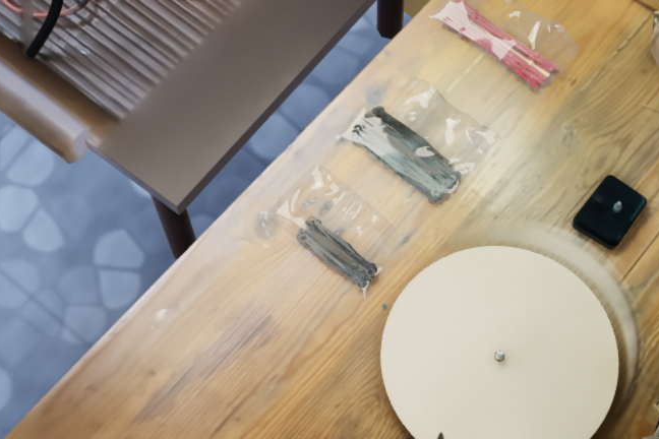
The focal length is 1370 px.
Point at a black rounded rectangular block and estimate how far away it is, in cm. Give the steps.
Location: (605, 223)
Endpoints: (591, 238), (628, 185)
Size in pixels = √((628 - 591)² + (238 - 185)²) = 65 px
Actual size ≈ 6.2 cm
Distance from the camera = focal length · actual size / size in pixels = 1370 · 6.2 / 65 = 130.7 cm
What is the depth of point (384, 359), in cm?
121.3
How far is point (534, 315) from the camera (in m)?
1.227
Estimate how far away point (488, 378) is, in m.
1.205
